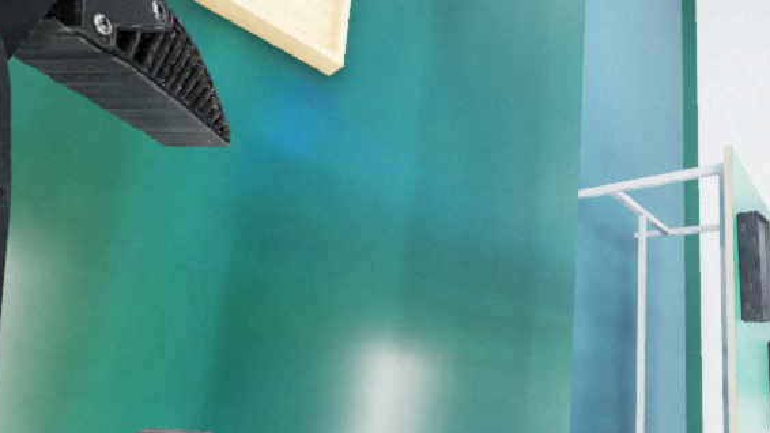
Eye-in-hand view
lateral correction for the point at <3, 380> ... Left
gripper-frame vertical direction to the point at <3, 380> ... Down
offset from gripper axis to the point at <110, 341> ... Left 14.2 centimeters and down 3.6 centimeters
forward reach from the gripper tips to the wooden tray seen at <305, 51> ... 21.9 centimeters
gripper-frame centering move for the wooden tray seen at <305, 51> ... Left 3.3 centimeters and up 23.2 centimeters
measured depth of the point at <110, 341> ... 31.4 centimeters
